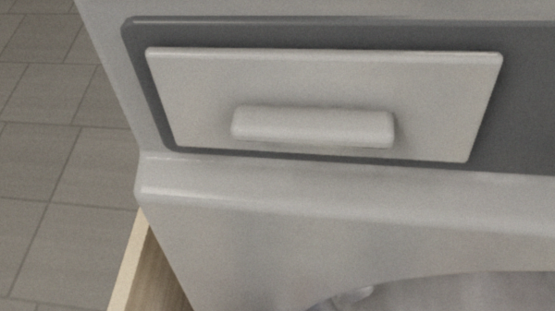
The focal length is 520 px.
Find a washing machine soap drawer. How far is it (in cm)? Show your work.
Pixel: (348, 121)
Endpoints: (162, 102), (486, 107)
Apparent size = √((486 − 162)² + (107 − 102)²) = 324 px
Real size ≈ 9.6 cm
Depth = focal length × real size ÷ apparent size = 520 × 9.6 ÷ 324 = 15.4 cm
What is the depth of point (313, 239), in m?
0.20
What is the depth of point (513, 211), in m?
0.17
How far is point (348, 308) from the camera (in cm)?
36.9
